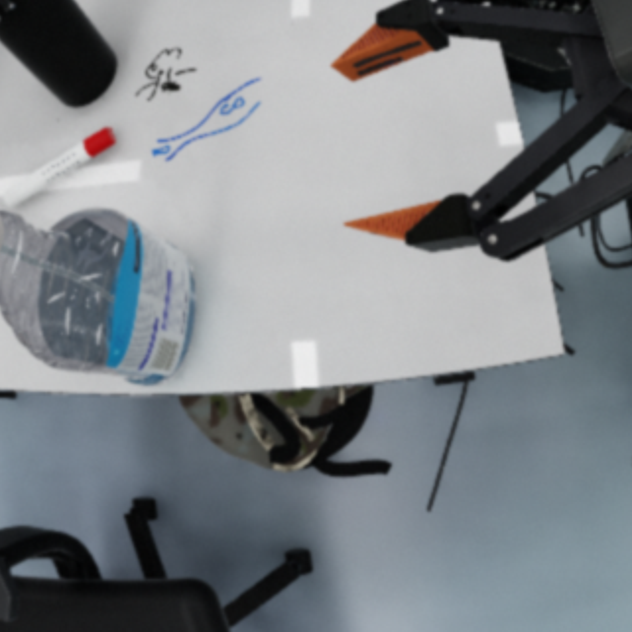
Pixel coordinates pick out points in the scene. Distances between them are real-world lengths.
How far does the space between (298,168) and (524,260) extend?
0.198 metres

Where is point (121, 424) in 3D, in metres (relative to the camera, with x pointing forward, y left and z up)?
(1.284, 0.470, -0.276)

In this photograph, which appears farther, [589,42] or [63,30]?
[63,30]

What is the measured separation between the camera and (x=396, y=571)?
1.117 m

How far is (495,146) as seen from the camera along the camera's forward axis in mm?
415

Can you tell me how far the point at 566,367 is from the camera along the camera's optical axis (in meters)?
1.103

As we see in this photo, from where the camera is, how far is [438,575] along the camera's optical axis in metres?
1.098

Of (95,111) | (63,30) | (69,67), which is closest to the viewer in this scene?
(63,30)

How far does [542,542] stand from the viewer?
3.488ft

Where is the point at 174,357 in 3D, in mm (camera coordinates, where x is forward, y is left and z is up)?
(410, 106, -34)

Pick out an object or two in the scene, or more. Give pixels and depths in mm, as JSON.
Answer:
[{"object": "white marker pen", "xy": [58, 168], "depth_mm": 476}, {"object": "spray bottle", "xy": [125, 321], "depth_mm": 335}]

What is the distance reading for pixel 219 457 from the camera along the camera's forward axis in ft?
4.023

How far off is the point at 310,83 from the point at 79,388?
13.23 inches

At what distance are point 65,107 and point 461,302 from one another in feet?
1.416

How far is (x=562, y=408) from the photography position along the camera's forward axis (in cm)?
109.4

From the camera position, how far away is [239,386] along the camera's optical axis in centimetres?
42.9

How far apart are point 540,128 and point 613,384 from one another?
629 mm

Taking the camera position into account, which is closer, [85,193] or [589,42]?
[589,42]
